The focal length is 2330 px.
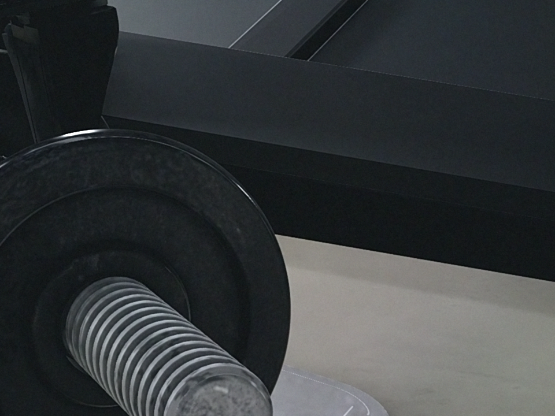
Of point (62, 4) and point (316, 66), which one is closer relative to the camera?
point (62, 4)

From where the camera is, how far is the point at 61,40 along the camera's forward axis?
24.63 inches

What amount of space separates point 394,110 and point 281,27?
0.139 metres

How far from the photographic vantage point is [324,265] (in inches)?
35.36

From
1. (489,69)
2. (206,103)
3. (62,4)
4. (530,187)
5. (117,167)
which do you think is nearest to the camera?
(117,167)

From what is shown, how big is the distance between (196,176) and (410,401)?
25.8 cm

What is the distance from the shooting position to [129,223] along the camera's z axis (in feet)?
1.848

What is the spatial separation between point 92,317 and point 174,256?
35mm

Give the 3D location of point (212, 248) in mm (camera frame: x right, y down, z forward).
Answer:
(-16, 10, 571)

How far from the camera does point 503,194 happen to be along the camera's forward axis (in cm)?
89.6

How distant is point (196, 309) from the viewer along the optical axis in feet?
1.881

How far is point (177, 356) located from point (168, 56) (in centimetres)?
52.5

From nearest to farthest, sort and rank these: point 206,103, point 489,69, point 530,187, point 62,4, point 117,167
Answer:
point 117,167 → point 62,4 → point 530,187 → point 206,103 → point 489,69

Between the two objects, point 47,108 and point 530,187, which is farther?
point 530,187

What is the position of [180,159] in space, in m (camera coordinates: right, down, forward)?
(-0.023, -0.012, 0.561)

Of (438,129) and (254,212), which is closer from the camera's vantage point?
(254,212)

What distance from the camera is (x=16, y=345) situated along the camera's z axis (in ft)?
1.838

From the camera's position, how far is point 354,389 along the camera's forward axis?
2.547 ft

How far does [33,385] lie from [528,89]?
526mm

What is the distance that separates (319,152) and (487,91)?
104mm

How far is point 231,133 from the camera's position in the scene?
3.050 ft

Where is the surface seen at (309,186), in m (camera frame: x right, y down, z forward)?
(0.014, -0.009, 0.991)

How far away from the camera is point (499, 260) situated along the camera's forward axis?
3.193 feet
